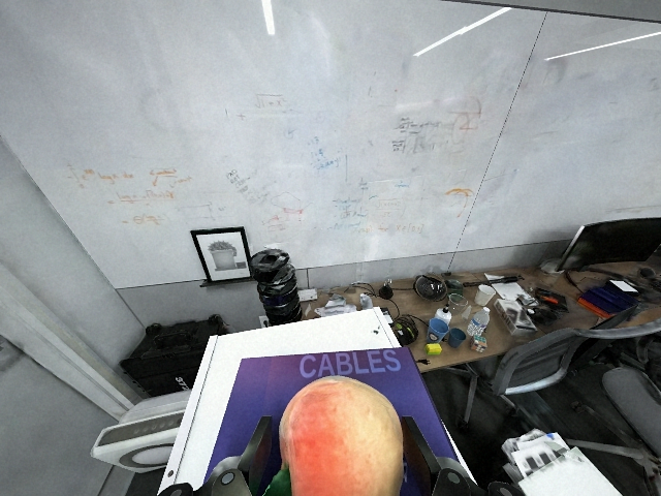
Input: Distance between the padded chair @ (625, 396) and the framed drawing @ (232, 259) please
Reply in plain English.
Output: The Euclidean distance from the padded chair @ (625, 396) to the framed drawing @ (232, 259) measures 2.237 meters.
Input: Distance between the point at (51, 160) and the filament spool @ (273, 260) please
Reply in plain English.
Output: The Euclidean distance from the point at (51, 160) to the filament spool @ (273, 260) measures 0.955 meters.
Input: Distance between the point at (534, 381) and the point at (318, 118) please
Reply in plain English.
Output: The Euclidean distance from the point at (534, 381) to the point at (318, 118) measures 1.773 meters.
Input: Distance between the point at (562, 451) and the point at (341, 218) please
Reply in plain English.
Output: The Euclidean distance from the point at (562, 451) to the point at (341, 218) measures 1.304 meters.
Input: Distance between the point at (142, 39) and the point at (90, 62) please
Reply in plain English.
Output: The Euclidean distance from the point at (142, 39) to the point at (90, 62) measures 0.197 meters.
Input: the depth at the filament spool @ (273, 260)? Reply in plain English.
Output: Along the camera's viewing axis, the filament spool @ (273, 260) is 1.066 meters out.
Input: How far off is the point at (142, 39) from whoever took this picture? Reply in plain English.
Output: The point at (142, 39) has a depth from the camera of 0.689 meters.
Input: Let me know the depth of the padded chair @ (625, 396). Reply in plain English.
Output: In camera coordinates, the padded chair @ (625, 396) has a depth of 1.063 meters.
